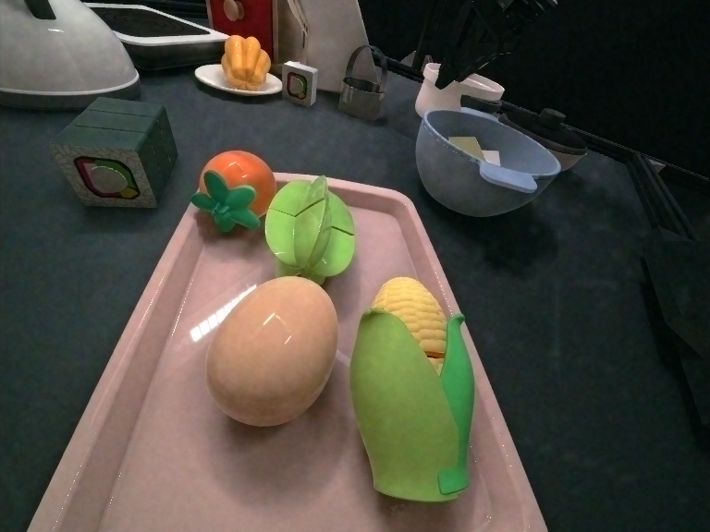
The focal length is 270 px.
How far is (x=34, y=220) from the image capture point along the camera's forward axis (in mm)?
144

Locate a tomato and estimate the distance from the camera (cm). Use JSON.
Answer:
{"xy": [237, 173], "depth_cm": 14.3}

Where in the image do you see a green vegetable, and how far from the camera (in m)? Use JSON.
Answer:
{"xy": [303, 211], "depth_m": 0.134}

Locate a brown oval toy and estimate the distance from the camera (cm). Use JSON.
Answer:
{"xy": [250, 377], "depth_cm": 7.5}

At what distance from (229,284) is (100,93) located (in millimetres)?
234

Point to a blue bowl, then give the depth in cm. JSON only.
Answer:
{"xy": [466, 191], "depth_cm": 20.4}

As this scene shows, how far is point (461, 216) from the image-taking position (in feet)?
0.772

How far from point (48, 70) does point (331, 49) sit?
279 mm

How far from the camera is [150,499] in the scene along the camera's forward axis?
0.082 meters

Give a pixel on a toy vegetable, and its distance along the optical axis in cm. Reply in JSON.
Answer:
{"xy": [241, 63], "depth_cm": 29.6}

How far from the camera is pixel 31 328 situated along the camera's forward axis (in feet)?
0.357

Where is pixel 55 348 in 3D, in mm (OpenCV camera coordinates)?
(-118, 32, 106)

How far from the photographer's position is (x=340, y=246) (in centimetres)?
13.8

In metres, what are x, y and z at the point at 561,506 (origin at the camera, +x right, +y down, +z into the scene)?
(0.080, 0.094, 0.105)

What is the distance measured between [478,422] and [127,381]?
13.4 cm

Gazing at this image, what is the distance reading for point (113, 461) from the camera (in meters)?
0.083

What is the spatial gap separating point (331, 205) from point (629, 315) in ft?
0.729

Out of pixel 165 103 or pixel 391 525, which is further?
pixel 165 103

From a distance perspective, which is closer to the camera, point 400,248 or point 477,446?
point 477,446

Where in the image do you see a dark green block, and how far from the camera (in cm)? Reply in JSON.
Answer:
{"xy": [82, 160], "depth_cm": 13.9}

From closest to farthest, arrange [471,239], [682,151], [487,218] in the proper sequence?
[471,239]
[487,218]
[682,151]

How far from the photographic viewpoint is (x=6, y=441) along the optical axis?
86mm

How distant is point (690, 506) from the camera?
4.49 inches
